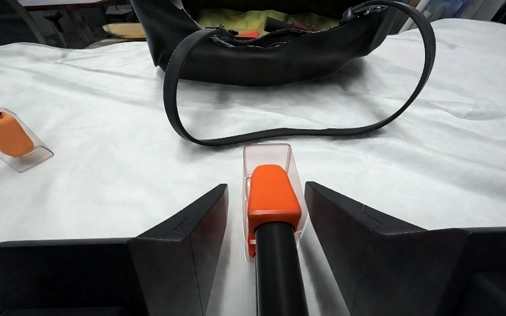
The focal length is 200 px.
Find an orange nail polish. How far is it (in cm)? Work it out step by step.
Pixel: (260, 199)
Opposite edges: (242, 193), (302, 191)
Size in the image = sqrt((302 - 242)**2 + (193 - 191)**2) = 60 px
Physical size ~ 2.6 cm
Distance from the camera = focal length * physical size / size in the image = 200 * 2.6 / 60 = 8.7 cm
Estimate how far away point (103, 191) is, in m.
0.152
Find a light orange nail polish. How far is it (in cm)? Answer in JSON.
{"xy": [22, 147], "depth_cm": 16.2}
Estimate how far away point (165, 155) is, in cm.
18.2
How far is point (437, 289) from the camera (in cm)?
3.8
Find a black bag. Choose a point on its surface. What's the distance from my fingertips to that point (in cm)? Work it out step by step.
Where the fingertips would meet: at (266, 192), depth ~ 10.8 cm
Black bag: at (266, 65), depth ~ 24.0 cm
Ahead = object depth - fingertip depth = 24.0 - 10.8 = 13.2 cm
Right of the fingertips ~ 0.9 cm
Down from the fingertips ~ -13.1 cm
Distance = sqrt(ahead**2 + right**2 + down**2) = sqrt(13.2**2 + 0.9**2 + (-13.1)**2) = 18.6 cm
